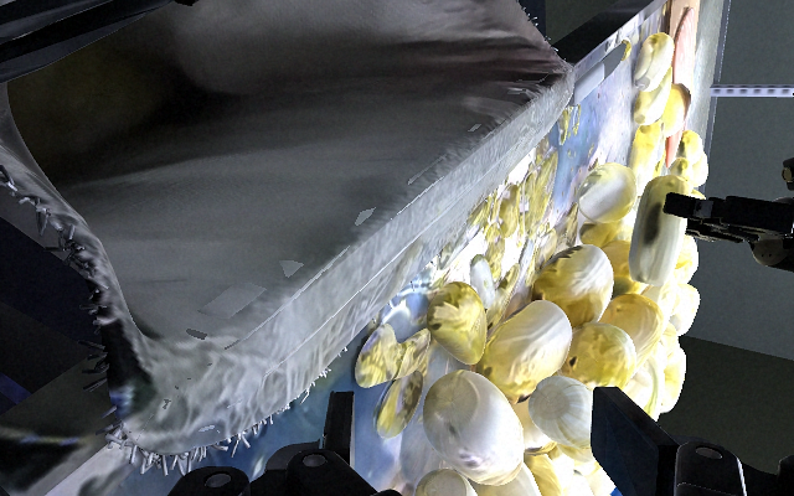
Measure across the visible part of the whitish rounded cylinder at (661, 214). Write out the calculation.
Physical span ≈ 11.4 cm
Endpoints: (646, 283), (671, 174)
Apparent span = √((671 - 646)² + (283 - 174)²) = 112 px
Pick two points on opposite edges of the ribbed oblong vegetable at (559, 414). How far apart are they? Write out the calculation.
Physical span ≈ 6.3 cm
Endpoints: (558, 443), (562, 375)
Apparent span = √((562 - 558)² + (443 - 375)²) = 68 px
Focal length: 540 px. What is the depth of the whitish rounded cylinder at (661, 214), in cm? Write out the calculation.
Depth = focal length · physical span / apparent span = 540 · 11.4 / 112 = 55.0 cm
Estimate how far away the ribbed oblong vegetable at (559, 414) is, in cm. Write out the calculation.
Depth = focal length · physical span / apparent span = 540 · 6.3 / 68 = 50.0 cm
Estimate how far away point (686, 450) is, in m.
0.115
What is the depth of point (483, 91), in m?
0.483
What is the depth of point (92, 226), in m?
0.377
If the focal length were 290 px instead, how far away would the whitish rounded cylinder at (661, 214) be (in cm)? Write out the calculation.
Depth = focal length · physical span / apparent span = 290 · 11.4 / 112 = 29.5 cm
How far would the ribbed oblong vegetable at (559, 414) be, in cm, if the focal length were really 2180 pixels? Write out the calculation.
Depth = focal length · physical span / apparent span = 2180 · 6.3 / 68 = 202.0 cm
